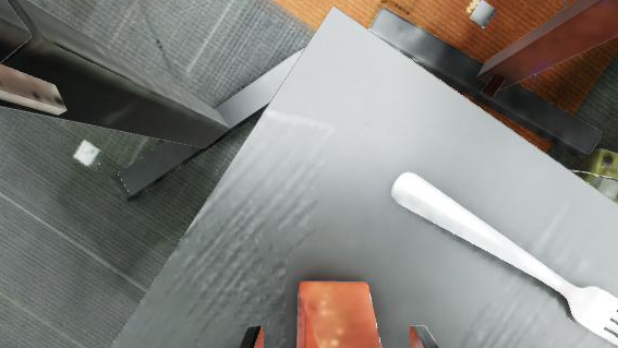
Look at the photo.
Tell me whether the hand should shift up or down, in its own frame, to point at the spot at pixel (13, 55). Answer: Up
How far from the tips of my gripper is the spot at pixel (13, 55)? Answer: 13.9 in
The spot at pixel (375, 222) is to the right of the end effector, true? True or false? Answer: True
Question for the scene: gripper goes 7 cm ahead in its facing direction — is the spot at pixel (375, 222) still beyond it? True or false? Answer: False
